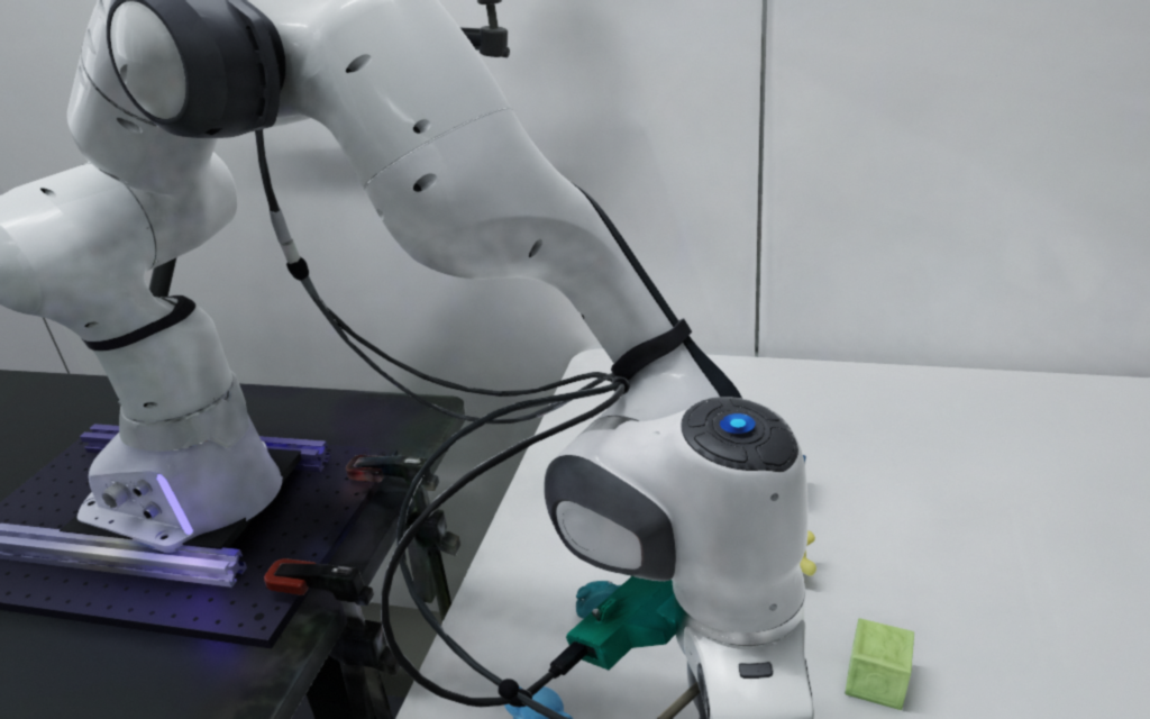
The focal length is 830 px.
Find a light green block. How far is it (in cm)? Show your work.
Position in the image: (873, 651)
Edges: (871, 702), (889, 625)
Size in pixels = sqrt((889 - 871)^2 + (702 - 625)^2) = 79 px
True size ≈ 7.5 cm
Distance = focal length * true size / size in pixels = 830 * 7.5 / 79 = 78.8 cm
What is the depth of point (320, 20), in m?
0.50
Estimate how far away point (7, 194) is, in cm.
70.9
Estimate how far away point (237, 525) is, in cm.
90.0
